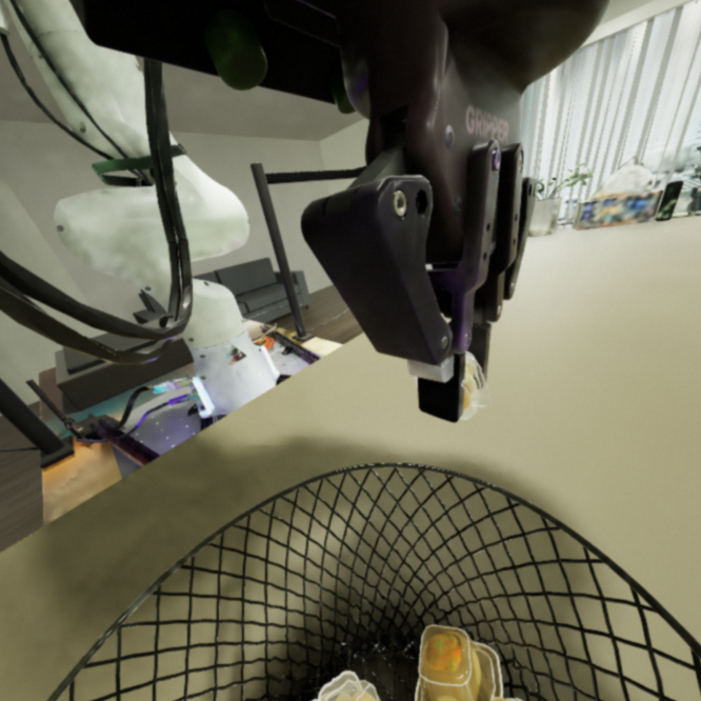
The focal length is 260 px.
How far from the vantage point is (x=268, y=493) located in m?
0.255

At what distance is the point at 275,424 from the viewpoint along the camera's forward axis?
0.350 metres

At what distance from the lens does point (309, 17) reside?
10.8cm

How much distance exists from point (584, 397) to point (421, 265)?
341mm

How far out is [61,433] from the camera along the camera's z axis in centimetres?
65.6

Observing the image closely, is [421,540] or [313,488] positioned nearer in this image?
[421,540]

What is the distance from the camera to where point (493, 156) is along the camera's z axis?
0.079m

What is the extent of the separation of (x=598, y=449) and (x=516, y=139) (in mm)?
267

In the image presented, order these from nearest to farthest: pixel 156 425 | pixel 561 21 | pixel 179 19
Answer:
pixel 561 21, pixel 179 19, pixel 156 425

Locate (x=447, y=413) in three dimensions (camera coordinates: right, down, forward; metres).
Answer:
(0.048, 0.032, 0.123)

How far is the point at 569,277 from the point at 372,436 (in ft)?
2.317

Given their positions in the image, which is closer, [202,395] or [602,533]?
[602,533]

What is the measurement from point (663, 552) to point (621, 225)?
5.046ft

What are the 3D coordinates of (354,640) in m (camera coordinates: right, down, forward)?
(0.003, 0.175, 0.146)

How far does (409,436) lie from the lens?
0.285 m

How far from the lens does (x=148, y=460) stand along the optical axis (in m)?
0.464

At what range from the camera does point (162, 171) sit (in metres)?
0.169

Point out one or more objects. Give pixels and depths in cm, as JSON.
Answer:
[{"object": "patterned box", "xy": [621, 214], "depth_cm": 112.7}, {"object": "black basket", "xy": [82, 664], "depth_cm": 8.3}, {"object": "packaged food", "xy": [478, 387], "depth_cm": 12.5}]
